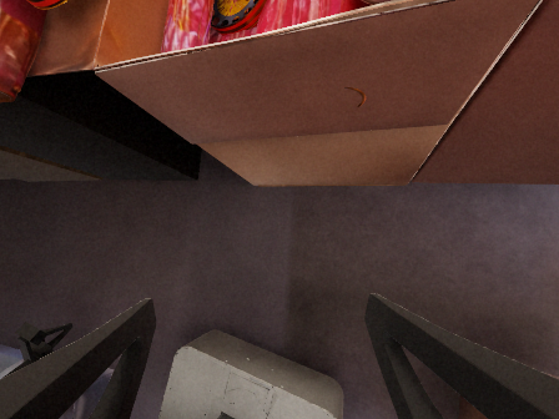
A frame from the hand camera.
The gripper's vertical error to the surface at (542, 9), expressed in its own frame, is 16.8 cm up.
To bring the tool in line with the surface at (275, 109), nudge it right.
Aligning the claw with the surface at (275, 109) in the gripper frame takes 3.7 cm right and 6.8 cm up.
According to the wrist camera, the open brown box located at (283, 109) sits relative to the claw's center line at 6.8 cm up.
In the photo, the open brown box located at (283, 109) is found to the right of the gripper.
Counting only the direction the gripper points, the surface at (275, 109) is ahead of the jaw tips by 39.6 cm.
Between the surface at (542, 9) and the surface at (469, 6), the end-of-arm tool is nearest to the surface at (469, 6).
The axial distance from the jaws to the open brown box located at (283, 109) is 39.4 cm.
